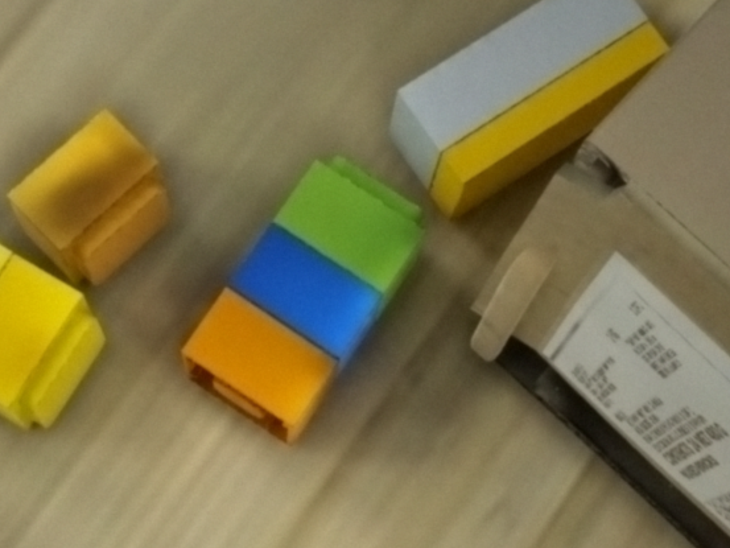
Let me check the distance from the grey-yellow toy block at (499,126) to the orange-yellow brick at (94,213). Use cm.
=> about 10.0 centimetres
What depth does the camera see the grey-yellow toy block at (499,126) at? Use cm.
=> about 40.3 centimetres
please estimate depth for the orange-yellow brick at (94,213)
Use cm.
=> about 39.2 centimetres
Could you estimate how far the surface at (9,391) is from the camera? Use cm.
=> about 38.0 centimetres
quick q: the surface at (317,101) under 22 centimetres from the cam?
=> no
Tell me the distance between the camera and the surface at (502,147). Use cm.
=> about 40.2 centimetres
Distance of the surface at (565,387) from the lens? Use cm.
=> about 41.4 centimetres
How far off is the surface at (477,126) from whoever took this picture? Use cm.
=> about 40.3 centimetres
